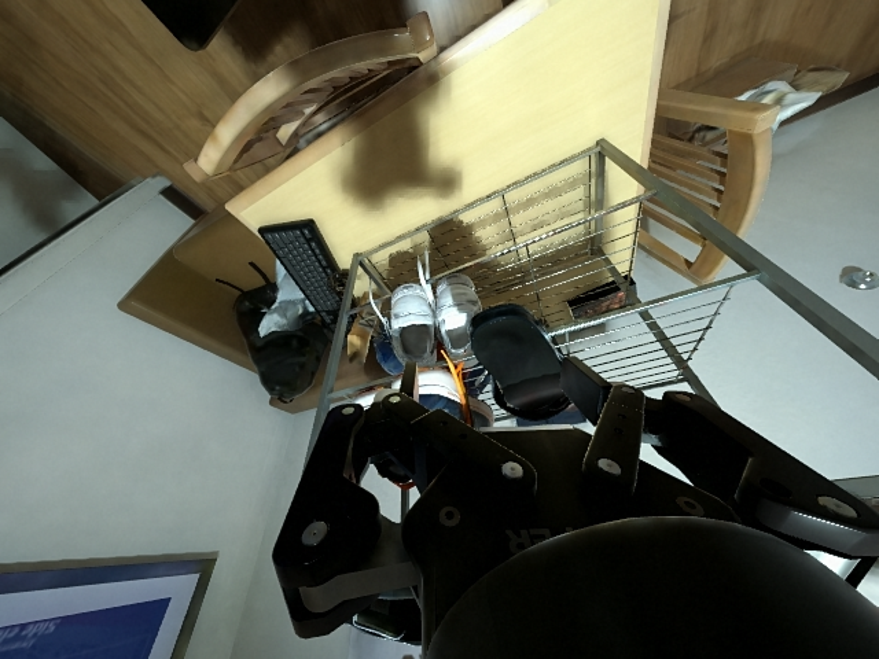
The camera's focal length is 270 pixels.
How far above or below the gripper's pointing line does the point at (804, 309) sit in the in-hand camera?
up by 0.5 in
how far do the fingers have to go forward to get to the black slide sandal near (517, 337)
5.3 in
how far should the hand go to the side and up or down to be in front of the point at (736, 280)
right by 12.0 in / up by 1.3 in
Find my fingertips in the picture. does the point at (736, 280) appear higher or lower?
higher
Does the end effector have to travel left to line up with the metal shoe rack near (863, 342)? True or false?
false
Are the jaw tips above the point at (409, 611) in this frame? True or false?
true
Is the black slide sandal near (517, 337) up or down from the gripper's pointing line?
down
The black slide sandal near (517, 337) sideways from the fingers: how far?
right by 2.6 in
